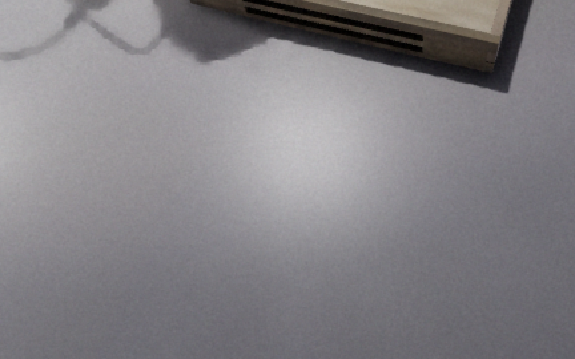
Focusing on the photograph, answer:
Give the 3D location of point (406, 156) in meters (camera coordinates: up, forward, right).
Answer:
(0.020, 0.667, 0.104)

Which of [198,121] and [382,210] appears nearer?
[382,210]

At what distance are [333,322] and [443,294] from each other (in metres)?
0.092

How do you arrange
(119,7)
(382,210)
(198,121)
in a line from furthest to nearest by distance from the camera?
(119,7) > (198,121) > (382,210)

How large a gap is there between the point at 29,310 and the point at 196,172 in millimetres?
185

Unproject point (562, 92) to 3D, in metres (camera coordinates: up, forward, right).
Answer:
(0.076, 0.667, 0.241)

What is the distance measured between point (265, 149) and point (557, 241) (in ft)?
0.847

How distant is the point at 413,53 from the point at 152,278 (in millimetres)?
307

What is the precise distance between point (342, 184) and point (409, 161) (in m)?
0.061

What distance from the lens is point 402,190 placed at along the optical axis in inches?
25.87

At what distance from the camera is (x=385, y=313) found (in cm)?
62.4

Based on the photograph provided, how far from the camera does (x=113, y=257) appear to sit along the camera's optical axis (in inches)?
26.50

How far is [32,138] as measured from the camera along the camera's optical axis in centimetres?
72.6

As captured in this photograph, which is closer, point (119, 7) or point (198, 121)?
point (198, 121)

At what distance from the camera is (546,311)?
60.7 cm

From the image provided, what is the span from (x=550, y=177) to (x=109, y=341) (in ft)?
1.290

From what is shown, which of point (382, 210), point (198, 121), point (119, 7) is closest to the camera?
point (382, 210)

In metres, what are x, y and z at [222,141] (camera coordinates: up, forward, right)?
(0.035, 0.697, -0.059)

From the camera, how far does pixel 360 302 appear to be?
0.630 metres

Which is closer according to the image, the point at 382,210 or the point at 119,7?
the point at 382,210

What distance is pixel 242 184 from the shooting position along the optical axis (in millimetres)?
680

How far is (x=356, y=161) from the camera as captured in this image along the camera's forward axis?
2.205 ft

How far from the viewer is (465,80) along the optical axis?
684 millimetres
